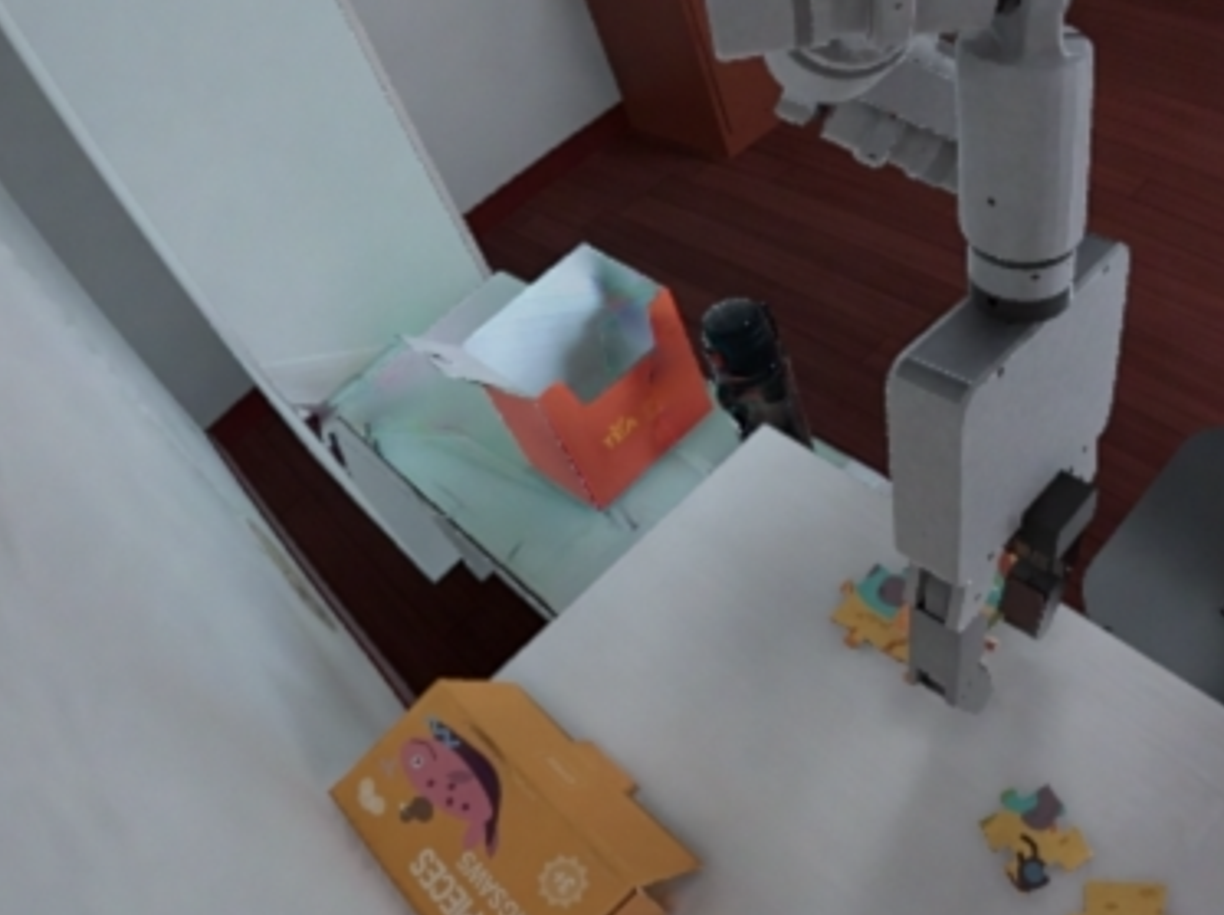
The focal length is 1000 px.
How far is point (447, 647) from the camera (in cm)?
171.3
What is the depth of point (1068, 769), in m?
0.610
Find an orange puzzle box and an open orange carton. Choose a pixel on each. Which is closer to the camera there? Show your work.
Orange puzzle box: at (474, 860), depth ≈ 60.3 cm
Open orange carton: at (638, 378), depth ≈ 112.8 cm
Comparison: 60.3 < 112.8
Closer: orange puzzle box
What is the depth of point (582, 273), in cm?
118.1
